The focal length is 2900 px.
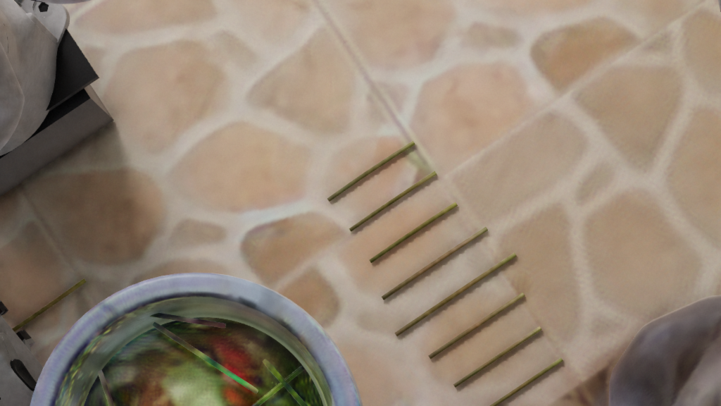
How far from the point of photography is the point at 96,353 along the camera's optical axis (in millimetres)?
2253

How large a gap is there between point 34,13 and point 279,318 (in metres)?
0.35

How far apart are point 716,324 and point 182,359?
44.5cm

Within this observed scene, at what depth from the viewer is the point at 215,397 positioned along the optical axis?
7.401ft

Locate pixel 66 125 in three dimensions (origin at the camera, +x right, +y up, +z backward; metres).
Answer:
(-0.243, 0.064, -2.398)

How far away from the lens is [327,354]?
7.235 feet

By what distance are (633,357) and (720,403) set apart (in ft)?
0.36

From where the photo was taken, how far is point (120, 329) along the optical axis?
2246 millimetres

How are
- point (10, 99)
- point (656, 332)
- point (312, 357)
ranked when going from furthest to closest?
point (656, 332), point (312, 357), point (10, 99)

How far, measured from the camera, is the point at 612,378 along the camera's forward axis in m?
2.44

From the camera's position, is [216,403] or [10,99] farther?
[216,403]

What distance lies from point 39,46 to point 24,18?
35 mm

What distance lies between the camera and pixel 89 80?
234.9cm

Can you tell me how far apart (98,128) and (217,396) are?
1.115ft

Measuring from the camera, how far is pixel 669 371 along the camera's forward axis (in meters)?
2.37

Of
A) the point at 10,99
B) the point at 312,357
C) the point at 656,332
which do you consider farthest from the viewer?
the point at 656,332

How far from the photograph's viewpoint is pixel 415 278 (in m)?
2.48

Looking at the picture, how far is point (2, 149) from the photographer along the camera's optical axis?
2343mm

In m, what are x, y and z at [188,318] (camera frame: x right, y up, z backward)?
(-0.134, -0.090, -2.254)

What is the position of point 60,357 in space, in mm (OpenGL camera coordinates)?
(-228, -117, -2212)

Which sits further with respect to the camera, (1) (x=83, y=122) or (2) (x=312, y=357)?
(1) (x=83, y=122)

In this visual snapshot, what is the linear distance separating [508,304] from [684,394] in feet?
0.64

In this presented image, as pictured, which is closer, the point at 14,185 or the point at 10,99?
the point at 10,99
